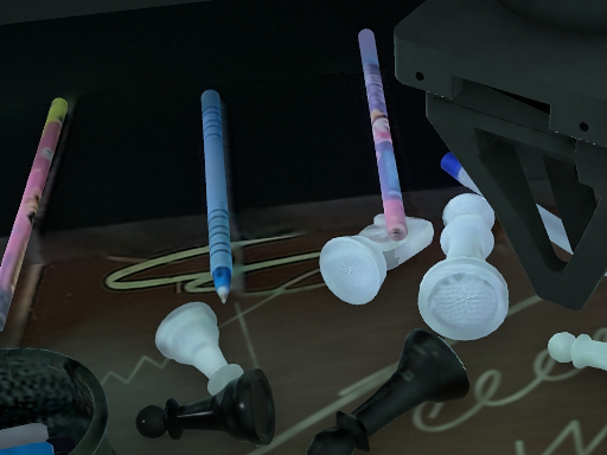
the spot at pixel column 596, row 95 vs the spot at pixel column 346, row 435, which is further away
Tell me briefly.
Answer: The spot at pixel column 346, row 435 is more distant.
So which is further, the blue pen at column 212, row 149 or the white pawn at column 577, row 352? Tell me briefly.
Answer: Farther: the blue pen
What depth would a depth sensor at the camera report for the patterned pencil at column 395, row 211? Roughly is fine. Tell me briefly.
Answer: Approximately 0.53 m.
